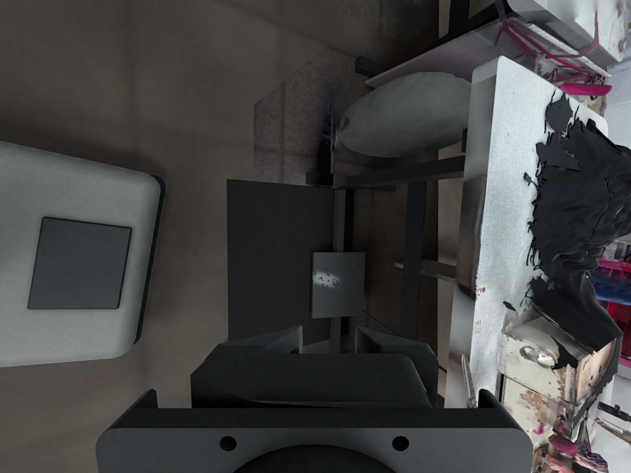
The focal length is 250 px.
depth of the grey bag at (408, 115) about 72.1 centimetres
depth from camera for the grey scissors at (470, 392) about 39.2 centimetres
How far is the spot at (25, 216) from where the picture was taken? about 58.0 centimetres
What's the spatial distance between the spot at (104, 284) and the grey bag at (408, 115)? about 89.8 centimetres
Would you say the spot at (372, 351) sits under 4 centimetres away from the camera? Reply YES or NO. NO
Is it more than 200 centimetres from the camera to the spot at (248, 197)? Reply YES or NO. NO
